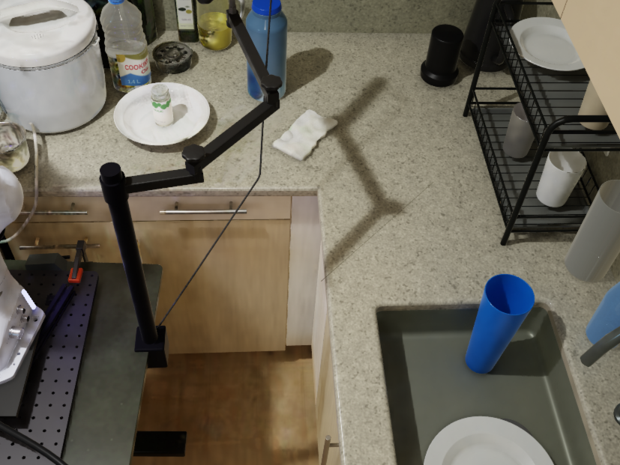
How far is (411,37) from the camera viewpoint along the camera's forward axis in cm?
204.7

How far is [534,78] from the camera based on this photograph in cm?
151.4

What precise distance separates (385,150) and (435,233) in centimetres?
27.7

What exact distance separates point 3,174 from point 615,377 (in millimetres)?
1166

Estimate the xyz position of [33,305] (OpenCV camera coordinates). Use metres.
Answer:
(-0.545, 0.145, 1.420)

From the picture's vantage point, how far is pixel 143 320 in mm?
1399

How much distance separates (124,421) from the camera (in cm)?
136.5

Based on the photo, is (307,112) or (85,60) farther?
(307,112)

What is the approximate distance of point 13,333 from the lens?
4.397ft

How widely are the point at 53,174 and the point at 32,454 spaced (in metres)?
0.64

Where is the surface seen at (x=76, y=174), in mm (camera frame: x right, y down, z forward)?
(-535, -134, 1644)

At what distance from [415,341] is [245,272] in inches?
23.20

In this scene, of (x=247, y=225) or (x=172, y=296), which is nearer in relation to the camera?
(x=247, y=225)

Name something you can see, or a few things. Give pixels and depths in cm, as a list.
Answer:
- white cup [567, 174]: 149.3 cm
- white rice cooker [46, 80]: 158.4 cm
- blue cup [498, 324]: 133.7 cm
- clear oil bottle [132, 66]: 175.8 cm

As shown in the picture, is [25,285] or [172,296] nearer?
[25,285]

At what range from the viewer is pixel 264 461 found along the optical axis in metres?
2.17

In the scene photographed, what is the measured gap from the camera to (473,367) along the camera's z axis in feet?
4.91

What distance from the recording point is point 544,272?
1.52m
